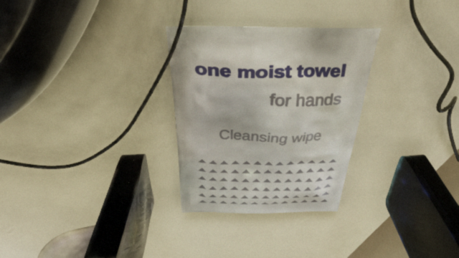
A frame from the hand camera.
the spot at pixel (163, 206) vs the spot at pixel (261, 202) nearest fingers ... The spot at pixel (261, 202).
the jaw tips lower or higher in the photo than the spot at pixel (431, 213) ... Higher.
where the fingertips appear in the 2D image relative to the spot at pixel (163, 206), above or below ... Above.
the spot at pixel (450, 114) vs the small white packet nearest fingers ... The small white packet.
